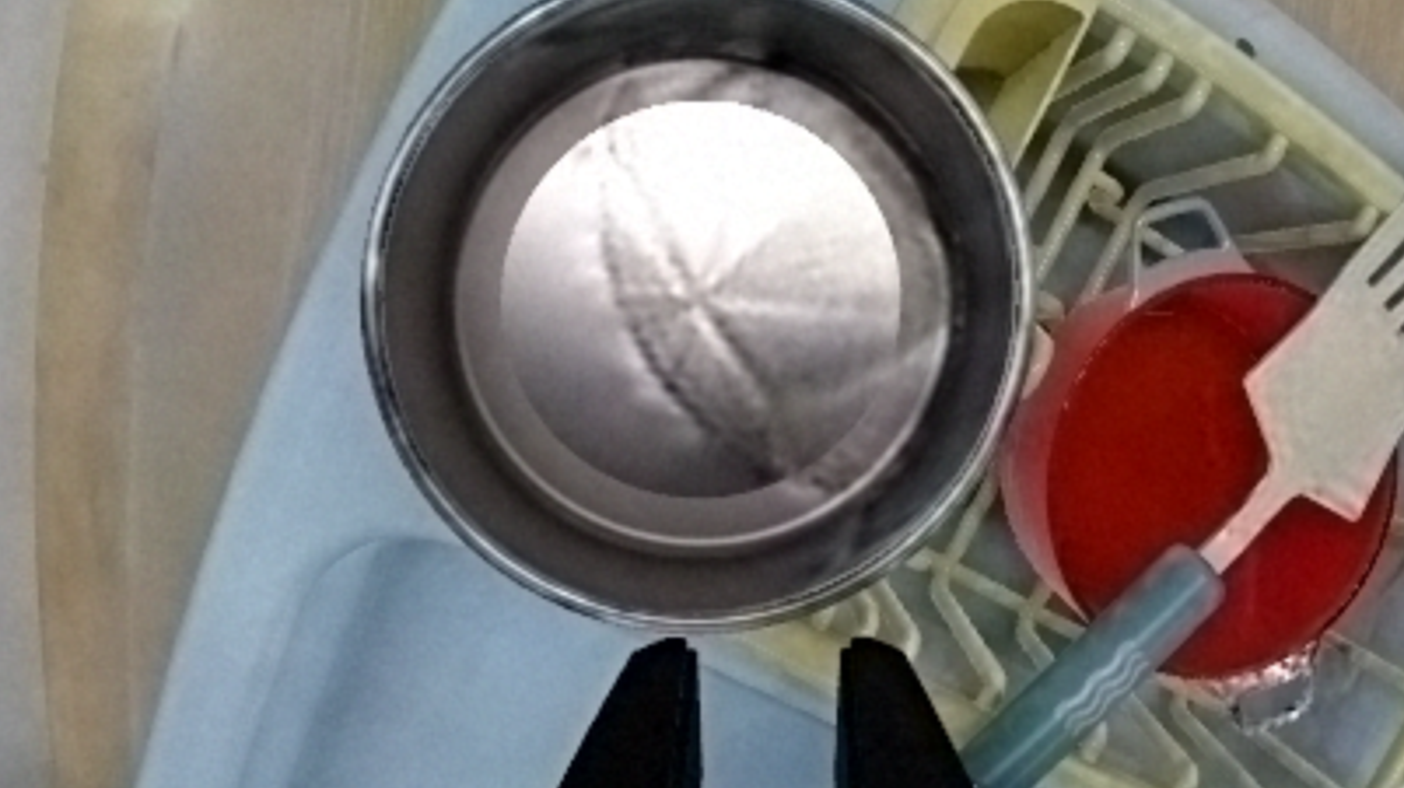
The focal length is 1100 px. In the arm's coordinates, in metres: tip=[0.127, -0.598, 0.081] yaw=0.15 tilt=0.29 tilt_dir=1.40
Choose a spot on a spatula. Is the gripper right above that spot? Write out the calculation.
Spatula: pixel (1325, 443)
Where the gripper would land: (739, 637)
Gap right in the image ≈ 0.113 m
Gap up in the image ≈ 0.034 m
Image right, in the arm's axes = (cos(yaw), sin(yaw)) = (cos(0.15), sin(0.15)) = (0.989, 0.149)
Image up, in the arm's axes = (-sin(yaw), cos(yaw)) = (-0.149, 0.989)
Move = gap right × image right + gap up × image up = 0.113 × (0.989, 0.149) + 0.034 × (-0.149, 0.989) = (0.107, 0.050) m
New position = tip + move = (0.127, -0.598) + (0.107, 0.050) = (0.234, -0.548) m
Distance to move = √(0.107² + 0.050²) = 0.118 m
Lined up (within 0.02 m)? 0.118 ≥ 0.02, so no
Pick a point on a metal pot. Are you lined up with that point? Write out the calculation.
Metal pot: pixel (589, 253)
Where the gripper would land: (739, 637)
Gap right in the image ≈ -0.025 m
Gap up in the image ≈ 0.068 m
Image right, in the arm's axes = (cos(yaw), sin(yaw)) = (cos(0.15), sin(0.15)) = (0.989, 0.149)
Image up, in the arm's axes = (-sin(yaw), cos(yaw)) = (-0.149, 0.989)
Move = gap right × image right + gap up × image up = -0.025 × (0.989, 0.149) + 0.068 × (-0.149, 0.989) = (-0.035, 0.064) m
New position = tip + move = (0.127, -0.598) + (-0.035, 0.064) = (0.092, -0.534) m
Distance to move = √((-0.035)² + 0.064²) = 0.073 m
Lined up (within 0.02 m)? 0.073 ≥ 0.02, so no
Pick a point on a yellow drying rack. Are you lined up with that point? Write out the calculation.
Yellow drying rack: pixel (1020, 47)
Where the gripper would land: (739, 637)
Gap right in the image ≈ 0.058 m
Gap up in the image ≈ 0.112 m
Image right, in the arm's axes = (cos(yaw), sin(yaw)) = (cos(0.15), sin(0.15)) = (0.989, 0.149)
Image up, in the arm's axes = (-sin(yaw), cos(yaw)) = (-0.149, 0.989)
Move = gap right × image right + gap up × image up = 0.058 × (0.989, 0.149) + 0.112 × (-0.149, 0.989) = (0.041, 0.119) m
New position = tip + move = (0.127, -0.598) + (0.041, 0.119) = (0.168, -0.479) m
Distance to move = √(0.041² + 0.119²) = 0.126 m
Lined up (within 0.02 m)? 0.126 ≥ 0.02, so no
